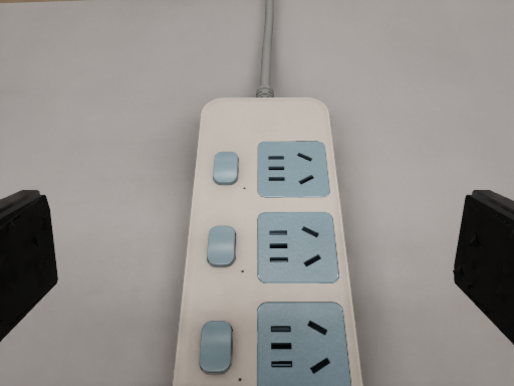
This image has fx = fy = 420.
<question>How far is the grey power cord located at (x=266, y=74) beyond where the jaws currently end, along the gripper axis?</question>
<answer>The grey power cord located at (x=266, y=74): 17.2 cm.</answer>
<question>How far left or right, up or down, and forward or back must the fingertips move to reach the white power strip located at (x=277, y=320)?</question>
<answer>I'd say 0.8 cm right, 5.4 cm down and 5.1 cm forward.</answer>
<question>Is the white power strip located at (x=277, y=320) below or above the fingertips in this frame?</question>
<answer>In the frame, the white power strip located at (x=277, y=320) is below the fingertips.</answer>
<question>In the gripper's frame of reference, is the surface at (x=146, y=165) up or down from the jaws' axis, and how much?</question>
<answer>The up/down offset of the surface at (x=146, y=165) from the tool axis, in gripper coordinates, is 1.2 cm down.</answer>
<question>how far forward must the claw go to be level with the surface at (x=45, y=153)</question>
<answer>Around 15.0 cm to go.</answer>
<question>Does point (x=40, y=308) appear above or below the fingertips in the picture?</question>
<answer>In the picture, point (x=40, y=308) is below the fingertips.</answer>
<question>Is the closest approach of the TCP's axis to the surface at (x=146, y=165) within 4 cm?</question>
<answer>no</answer>
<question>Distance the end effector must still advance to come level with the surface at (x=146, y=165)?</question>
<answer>It's 14.3 cm.</answer>
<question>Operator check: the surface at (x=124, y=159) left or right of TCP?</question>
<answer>The surface at (x=124, y=159)? left.</answer>
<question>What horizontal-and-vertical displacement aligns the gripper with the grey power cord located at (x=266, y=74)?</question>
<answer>Approximately 0.6 cm right and 3.8 cm up.</answer>
